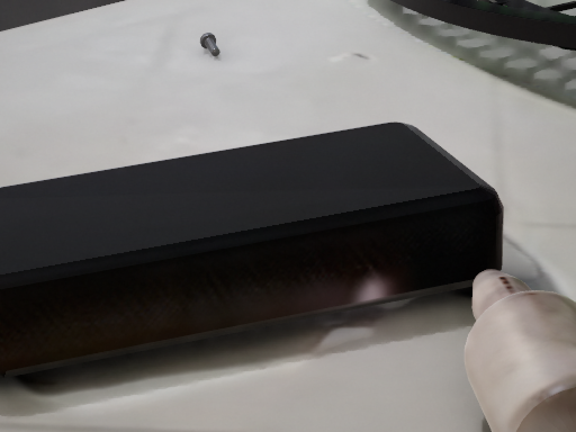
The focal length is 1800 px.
Question: Quick sanity check: the screw located at (209,41) more than 0.93 metres out from the camera?
Options: Yes | No
Answer: No

Question: The black flat case located at (440,233) is less than 0.3 metres from camera, true?
Options: Yes | No
Answer: No

Question: How far is the black flat case located at (440,233) away from the point at (101,194)?
Options: 0.063 metres | 0.090 metres | 0.044 metres | 0.031 metres
Answer: 0.090 metres

Question: How far does the point at (201,271) lie from the point of view of this shot?
Options: 0.964 metres | 0.444 metres | 2.091 metres | 4.536 metres
Answer: 0.444 metres

Question: distance the point at (475,249) and the screw located at (209,41)
Options: 0.209 metres | 0.369 metres
Answer: 0.209 metres

Question: Depth reading at the point at (350,264)?
Options: 0.776 metres | 0.460 metres | 0.162 metres | 0.273 metres
Answer: 0.460 metres

Question: Of the point at (513,336) and the point at (475,249), which one is farther from the camera?
Options: the point at (513,336) | the point at (475,249)
Answer: the point at (475,249)

